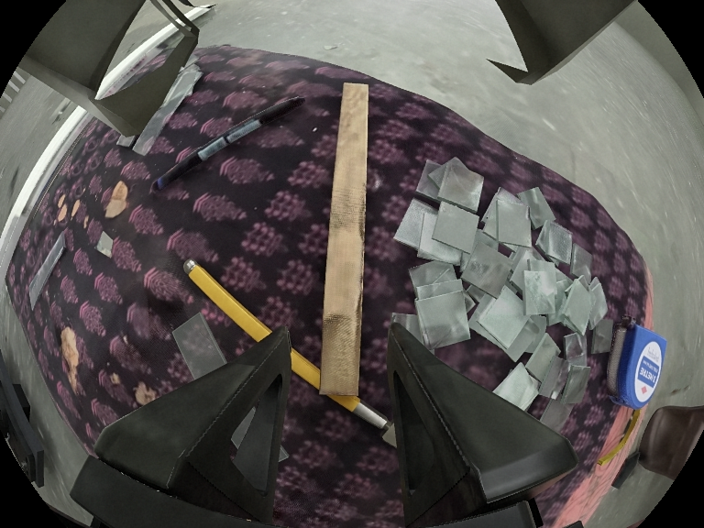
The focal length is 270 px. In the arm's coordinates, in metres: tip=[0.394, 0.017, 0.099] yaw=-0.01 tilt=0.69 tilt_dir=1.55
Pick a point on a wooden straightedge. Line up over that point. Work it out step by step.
Wooden straightedge: at (339, 295)
Going straight down, the gripper lands at: (341, 335)
Error right in the image ≈ -0.001 m
Error up in the image ≈ 0.019 m
Image right, in the arm's axes = (cos(yaw), sin(yaw)) = (cos(-0.01), sin(-0.01)) = (1.000, -0.010)
Image up, in the arm's axes = (-sin(yaw), cos(yaw)) = (0.010, 1.000)
Move = error right × image right + error up × image up = -0.001 × (1.000, -0.010) + 0.019 × (0.010, 1.000) = (-0.001, 0.019) m
Goal = tip + move = (0.394, 0.017) + (-0.001, 0.019) = (0.393, 0.036) m
Length of the move = √((-0.001)² + 0.019²) = 0.019 m
Lined up before moving (within 0.02 m)? 0.019 < 0.02, so yes
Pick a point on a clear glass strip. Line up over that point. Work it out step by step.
Clear glass strip: at (152, 127)
Going straight down, the gripper lands at: (341, 335)
Error right in the image ≈ -0.190 m
Error up in the image ≈ 0.177 m
Image right, in the arm's axes = (cos(yaw), sin(yaw)) = (cos(-0.01), sin(-0.01)) = (1.000, -0.010)
Image up, in the arm's axes = (-sin(yaw), cos(yaw)) = (0.010, 1.000)
Move = error right × image right + error up × image up = -0.190 × (1.000, -0.010) + 0.177 × (0.010, 1.000) = (-0.188, 0.179) m
Goal = tip + move = (0.394, 0.017) + (-0.188, 0.179) = (0.206, 0.196) m
Length of the move = √((-0.188)² + 0.179²) = 0.260 m
Lined up before moving (within 0.02 m)? 0.260 ≥ 0.02, so no
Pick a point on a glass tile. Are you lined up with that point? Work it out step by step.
Glass tile: at (559, 236)
Going straight down, the gripper lands at: (341, 335)
Error right in the image ≈ 0.152 m
Error up in the image ≈ 0.058 m
Image right, in the arm's axes = (cos(yaw), sin(yaw)) = (cos(-0.01), sin(-0.01)) = (1.000, -0.010)
Image up, in the arm's axes = (-sin(yaw), cos(yaw)) = (0.010, 1.000)
Move = error right × image right + error up × image up = 0.152 × (1.000, -0.010) + 0.058 × (0.010, 1.000) = (0.153, 0.056) m
Goal = tip + move = (0.394, 0.017) + (0.153, 0.056) = (0.547, 0.073) m
Length of the move = √(0.153² + 0.056²) = 0.163 m
Lined up (within 0.02 m)? 0.163 ≥ 0.02, so no
